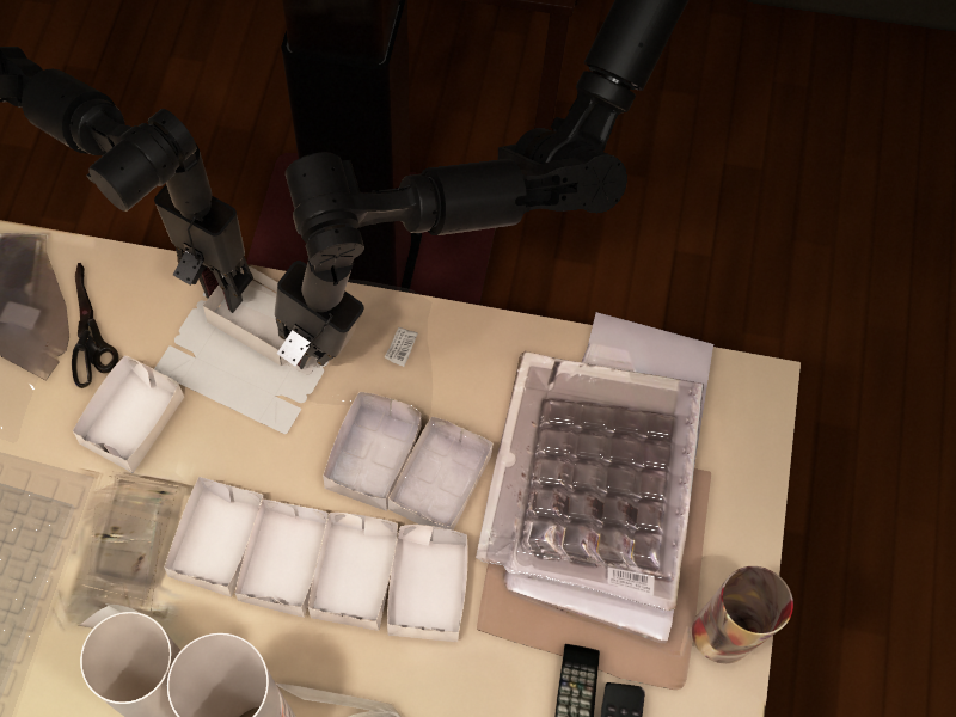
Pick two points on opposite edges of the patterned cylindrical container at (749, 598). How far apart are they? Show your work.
Physical size ≈ 7.6 cm
Opposite edges: (719, 587), (762, 642)
Size in the image = √((762 - 719)² + (642 - 587)²) = 70 px
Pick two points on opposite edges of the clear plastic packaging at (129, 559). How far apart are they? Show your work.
Physical size ≈ 7.9 cm
Opposite edges: (90, 554), (156, 564)
Size in the image = √((156 - 90)² + (564 - 554)²) = 67 px
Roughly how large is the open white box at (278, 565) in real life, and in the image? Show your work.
Physical size ≈ 12.5 cm
Opposite edges: (268, 608), (294, 505)
Size in the image = √((294 - 268)² + (608 - 505)²) = 106 px
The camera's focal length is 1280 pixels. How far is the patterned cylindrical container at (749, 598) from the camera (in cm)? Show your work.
Depth = focal length · physical size / size in the image = 1280 · 7.6 / 70 = 139.0 cm
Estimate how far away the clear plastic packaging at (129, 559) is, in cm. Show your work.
Depth = focal length · physical size / size in the image = 1280 · 7.9 / 67 = 150.9 cm
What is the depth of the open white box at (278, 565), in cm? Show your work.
Depth = focal length · physical size / size in the image = 1280 · 12.5 / 106 = 150.9 cm
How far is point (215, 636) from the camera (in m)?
1.161
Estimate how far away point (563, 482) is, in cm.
153.8
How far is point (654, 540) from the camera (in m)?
1.495
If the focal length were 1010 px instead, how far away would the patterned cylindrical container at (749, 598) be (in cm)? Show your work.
Depth = focal length · physical size / size in the image = 1010 · 7.6 / 70 = 109.7 cm
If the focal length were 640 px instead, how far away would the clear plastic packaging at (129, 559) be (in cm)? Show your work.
Depth = focal length · physical size / size in the image = 640 · 7.9 / 67 = 75.5 cm
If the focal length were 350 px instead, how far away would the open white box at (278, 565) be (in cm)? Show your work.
Depth = focal length · physical size / size in the image = 350 · 12.5 / 106 = 41.3 cm
